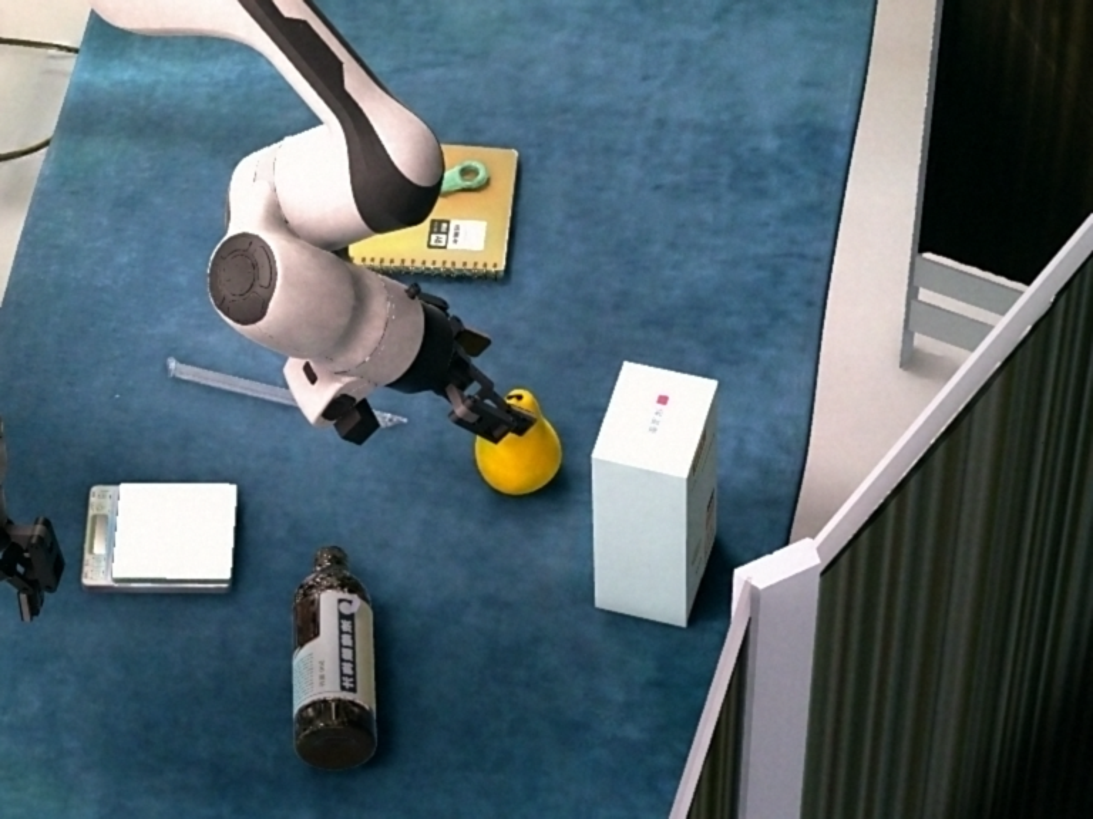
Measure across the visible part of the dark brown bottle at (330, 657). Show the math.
True size ≈ 6.5 cm
Opposite edges: (293, 658), (374, 657)
Apparent size = √((374 - 293)² + (658 - 657)²) = 81 px
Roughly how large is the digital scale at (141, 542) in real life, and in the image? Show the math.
True size ≈ 12.6 cm
Opposite edges: (85, 538), (234, 538)
Apparent size = 234 - 85 = 149 px
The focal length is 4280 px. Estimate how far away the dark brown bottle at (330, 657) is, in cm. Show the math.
Depth = focal length × true size / apparent size = 4280 × 6.5 / 81 = 343.5 cm
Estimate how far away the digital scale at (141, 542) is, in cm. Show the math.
Depth = focal length × true size / apparent size = 4280 × 12.6 / 149 = 361.9 cm
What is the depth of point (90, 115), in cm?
389.5
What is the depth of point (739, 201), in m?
3.828
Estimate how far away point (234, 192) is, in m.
3.368
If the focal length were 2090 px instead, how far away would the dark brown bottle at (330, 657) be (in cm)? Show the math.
Depth = focal length × true size / apparent size = 2090 × 6.5 / 81 = 167.7 cm
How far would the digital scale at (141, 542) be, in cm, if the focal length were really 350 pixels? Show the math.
Depth = focal length × true size / apparent size = 350 × 12.6 / 149 = 29.6 cm
